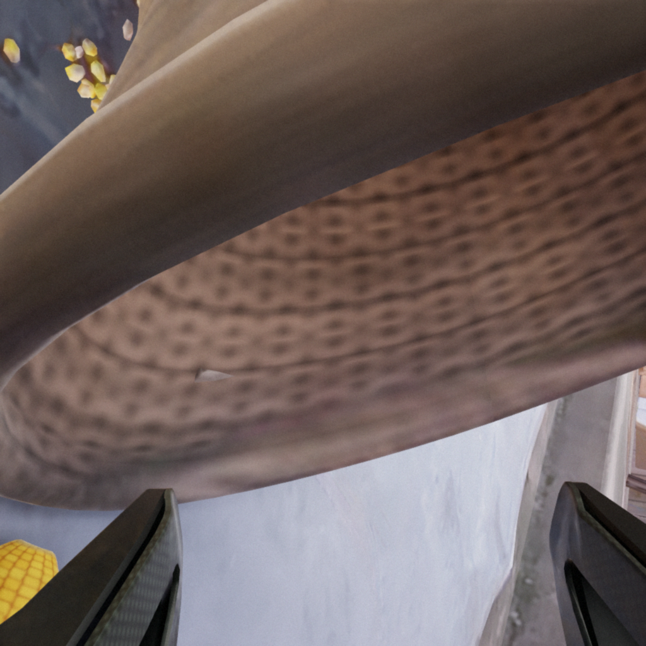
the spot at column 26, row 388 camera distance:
28.4 centimeters
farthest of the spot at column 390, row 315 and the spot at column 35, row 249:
the spot at column 390, row 315
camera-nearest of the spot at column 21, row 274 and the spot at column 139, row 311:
the spot at column 21, row 274
